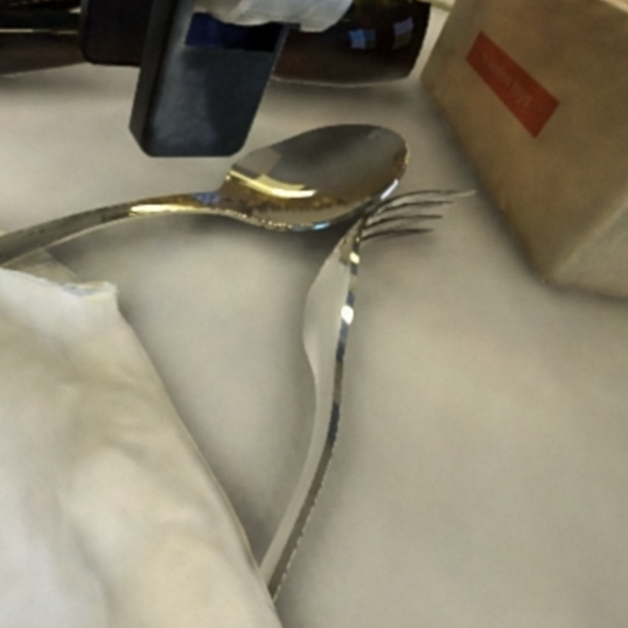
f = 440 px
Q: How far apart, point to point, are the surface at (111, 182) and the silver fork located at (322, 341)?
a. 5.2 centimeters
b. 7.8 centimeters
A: b.
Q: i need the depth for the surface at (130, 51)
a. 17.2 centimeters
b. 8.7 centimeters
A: b.
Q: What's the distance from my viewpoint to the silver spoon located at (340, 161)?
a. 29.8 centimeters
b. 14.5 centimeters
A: b.
